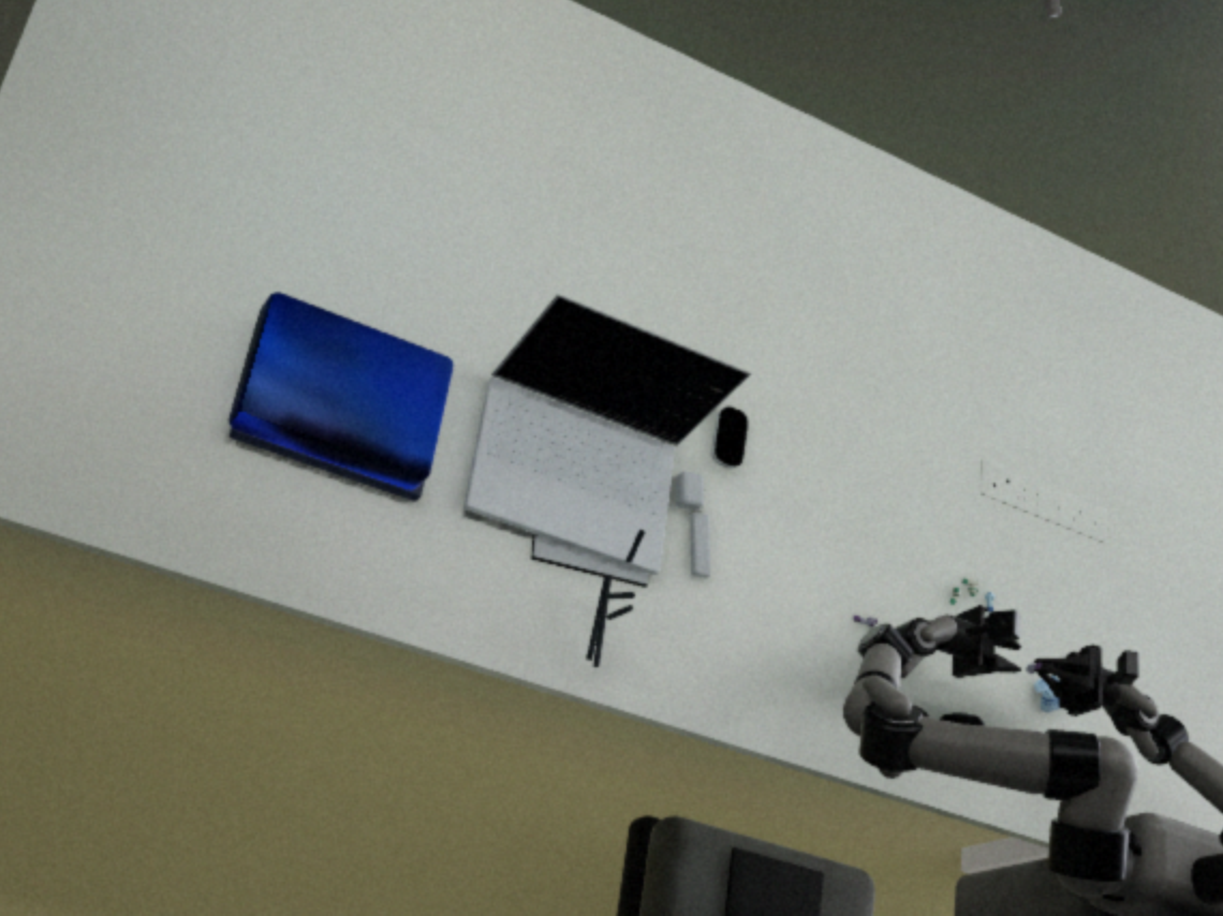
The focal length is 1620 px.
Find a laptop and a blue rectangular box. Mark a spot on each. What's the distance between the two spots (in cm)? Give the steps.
Laptop: at (661, 378), depth: about 235.5 cm
Blue rectangular box: at (361, 374), depth: about 219.1 cm
Gap across the image: about 41.2 cm
Depth gap = 235.5 - 219.1 = 16.4 cm
Distance = sqrt(gap across the image^2 + depth gap^2) = sqrt(41.2^2 + 16.4^2) = 44.3 cm
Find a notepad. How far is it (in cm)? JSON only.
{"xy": [548, 545], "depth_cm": 233.2}
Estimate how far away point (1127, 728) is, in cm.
253.0
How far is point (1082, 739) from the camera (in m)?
2.034
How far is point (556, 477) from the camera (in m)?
2.364
